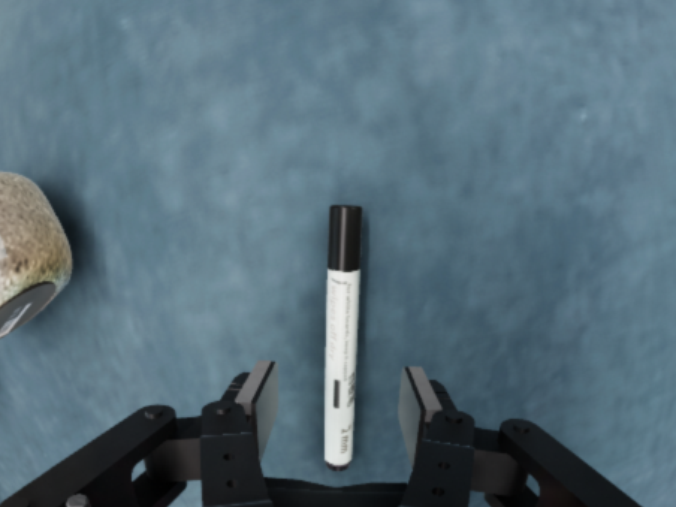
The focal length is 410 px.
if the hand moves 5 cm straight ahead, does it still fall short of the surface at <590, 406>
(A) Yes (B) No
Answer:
A
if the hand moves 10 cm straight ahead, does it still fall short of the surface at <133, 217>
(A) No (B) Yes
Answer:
A
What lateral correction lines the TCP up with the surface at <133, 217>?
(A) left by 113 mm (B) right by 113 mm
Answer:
A
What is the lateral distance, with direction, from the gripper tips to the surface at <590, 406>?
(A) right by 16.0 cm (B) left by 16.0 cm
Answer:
A
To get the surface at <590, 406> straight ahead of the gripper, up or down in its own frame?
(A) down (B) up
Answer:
A
